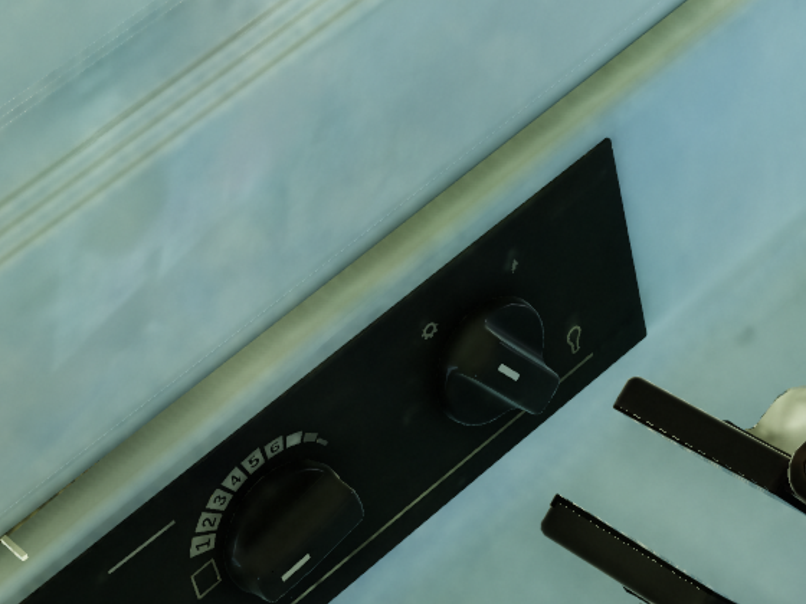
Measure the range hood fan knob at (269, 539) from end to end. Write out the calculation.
Physical size: about 2.6 cm
Edge pixels: (231, 578), (336, 473)
Size in pixels = sqrt((336 - 231)^2 + (578 - 473)^2) = 148 px
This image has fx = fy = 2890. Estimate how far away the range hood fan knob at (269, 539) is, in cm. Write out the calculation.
Depth = focal length * physical size / size in pixels = 2890 * 2.6 / 148 = 50.8 cm
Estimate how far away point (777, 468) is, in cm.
47.9
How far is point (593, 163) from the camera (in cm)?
52.6
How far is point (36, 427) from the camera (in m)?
0.452
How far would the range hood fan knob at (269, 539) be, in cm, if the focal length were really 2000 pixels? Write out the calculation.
Depth = focal length * physical size / size in pixels = 2000 * 2.6 / 148 = 35.1 cm
